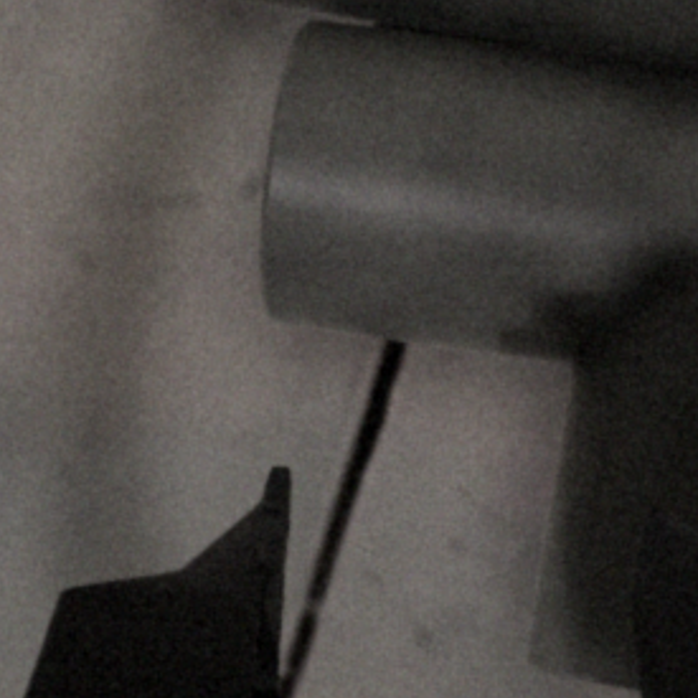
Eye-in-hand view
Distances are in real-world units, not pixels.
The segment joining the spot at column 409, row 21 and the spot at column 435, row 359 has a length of 3.8 centimetres.
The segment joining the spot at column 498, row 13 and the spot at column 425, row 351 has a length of 4.1 centimetres.
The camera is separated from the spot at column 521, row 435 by 20.0 centimetres.
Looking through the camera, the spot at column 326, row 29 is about 18.3 centimetres away.
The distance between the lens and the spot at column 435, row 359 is 20.3 centimetres.
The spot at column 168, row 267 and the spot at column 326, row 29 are 3.8 centimetres apart.
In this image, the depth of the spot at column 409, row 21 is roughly 18.9 centimetres.
